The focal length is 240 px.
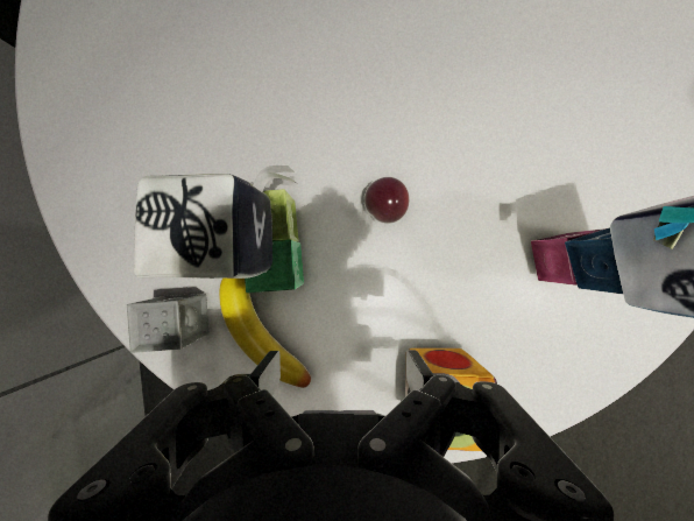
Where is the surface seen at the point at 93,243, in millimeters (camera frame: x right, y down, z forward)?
(-325, -23, 315)

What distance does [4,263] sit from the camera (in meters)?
0.670

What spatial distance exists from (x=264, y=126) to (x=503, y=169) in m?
0.316

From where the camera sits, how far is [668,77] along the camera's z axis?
0.310m

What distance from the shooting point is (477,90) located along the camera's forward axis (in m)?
0.311

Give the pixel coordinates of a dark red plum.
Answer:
[389,199]

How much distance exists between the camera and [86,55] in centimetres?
31.3

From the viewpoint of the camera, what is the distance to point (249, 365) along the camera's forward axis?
31.6cm

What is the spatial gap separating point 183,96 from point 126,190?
141 mm

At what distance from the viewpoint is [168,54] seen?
12.30 inches

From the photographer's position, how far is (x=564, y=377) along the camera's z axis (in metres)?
0.315

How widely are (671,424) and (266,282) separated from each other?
6.305 ft

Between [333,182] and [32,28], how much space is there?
16.64 inches

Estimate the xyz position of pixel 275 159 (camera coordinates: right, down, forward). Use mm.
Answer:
(-92, -131, 313)

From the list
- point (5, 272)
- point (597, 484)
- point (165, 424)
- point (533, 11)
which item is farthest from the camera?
point (597, 484)

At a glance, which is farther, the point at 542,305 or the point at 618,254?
the point at 542,305

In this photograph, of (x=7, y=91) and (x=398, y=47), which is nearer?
(x=398, y=47)

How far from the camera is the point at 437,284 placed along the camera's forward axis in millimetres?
314
